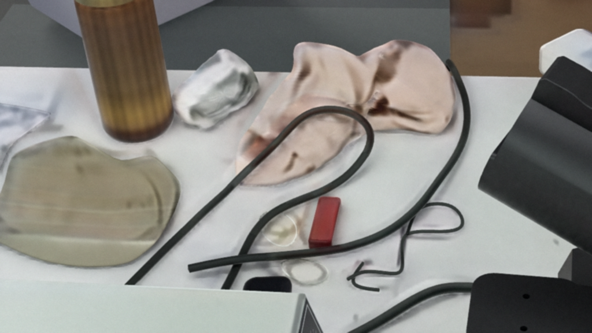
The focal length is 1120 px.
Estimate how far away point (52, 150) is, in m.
1.077
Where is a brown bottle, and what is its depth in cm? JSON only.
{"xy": [122, 48], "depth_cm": 103.3}
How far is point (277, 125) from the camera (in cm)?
107.9
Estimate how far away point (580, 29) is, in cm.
114.8
